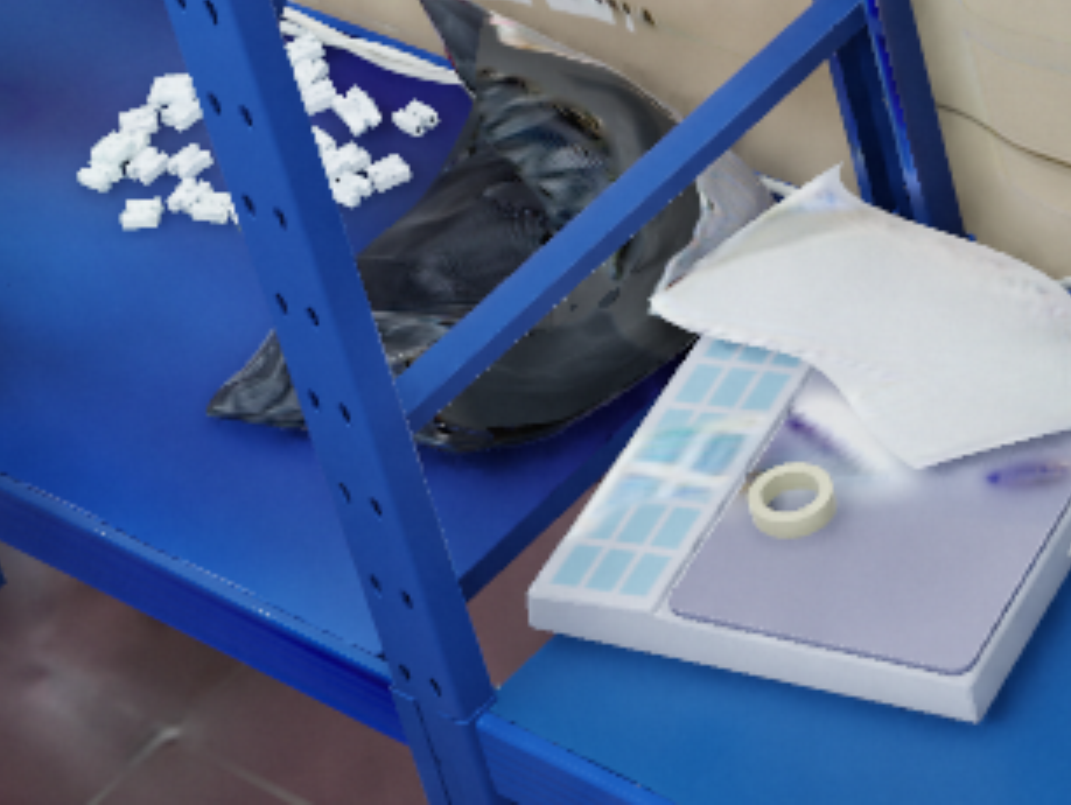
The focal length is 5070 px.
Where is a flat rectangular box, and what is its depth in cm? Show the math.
Location: (915, 628)
Endpoints: (605, 479), (1064, 577)
Apparent span = √((1064 − 605)² + (577 − 479)²) = 469 px
True span ≈ 24.6 cm
Distance from the camera = focal length × true span / apparent span = 5070 × 24.6 / 469 = 265.9 cm
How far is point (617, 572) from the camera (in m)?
2.539
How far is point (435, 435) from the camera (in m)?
2.669
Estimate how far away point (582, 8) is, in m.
2.855
